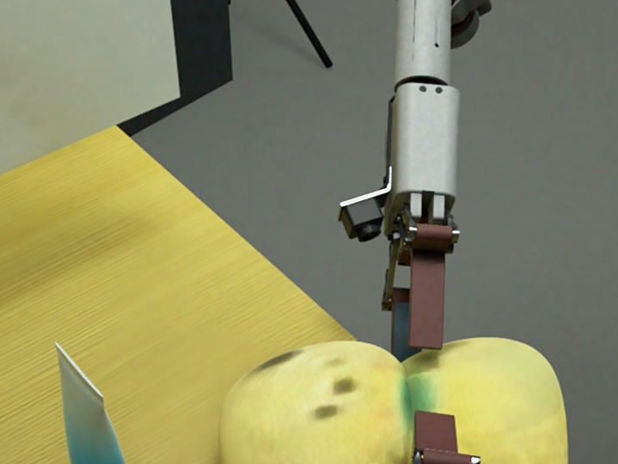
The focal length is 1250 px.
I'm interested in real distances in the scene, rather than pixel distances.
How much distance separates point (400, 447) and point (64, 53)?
0.332 meters

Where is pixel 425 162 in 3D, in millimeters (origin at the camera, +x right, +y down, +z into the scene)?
(77, -46, 827)

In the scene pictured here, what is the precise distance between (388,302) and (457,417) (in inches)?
6.34

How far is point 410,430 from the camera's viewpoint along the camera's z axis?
751 mm

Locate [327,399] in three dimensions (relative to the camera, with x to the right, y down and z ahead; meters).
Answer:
(0.011, 0.102, 0.759)

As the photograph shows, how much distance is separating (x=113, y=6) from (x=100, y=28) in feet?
0.056

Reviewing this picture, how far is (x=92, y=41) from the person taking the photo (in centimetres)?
82.5

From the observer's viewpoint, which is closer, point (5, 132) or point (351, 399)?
point (351, 399)

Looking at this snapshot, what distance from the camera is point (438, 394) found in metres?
0.764

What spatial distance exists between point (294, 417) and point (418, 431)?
0.144 metres

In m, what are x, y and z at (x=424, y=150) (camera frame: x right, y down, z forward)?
(0.077, -0.054, 0.830)

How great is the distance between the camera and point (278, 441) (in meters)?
0.752

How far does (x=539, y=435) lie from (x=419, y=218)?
0.537 feet

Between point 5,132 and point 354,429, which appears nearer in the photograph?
point 354,429

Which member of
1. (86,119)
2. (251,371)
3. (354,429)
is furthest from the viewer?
(86,119)

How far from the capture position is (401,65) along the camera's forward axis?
2.925 feet

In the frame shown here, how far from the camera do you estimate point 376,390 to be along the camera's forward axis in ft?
2.497

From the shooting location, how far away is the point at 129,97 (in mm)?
872

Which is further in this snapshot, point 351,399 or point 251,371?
point 251,371

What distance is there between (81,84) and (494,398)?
1.123 feet

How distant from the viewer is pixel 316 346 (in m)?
0.810

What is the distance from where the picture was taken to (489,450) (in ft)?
2.417

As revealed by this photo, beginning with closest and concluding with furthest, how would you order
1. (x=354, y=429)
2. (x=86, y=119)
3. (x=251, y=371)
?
(x=354, y=429) → (x=251, y=371) → (x=86, y=119)
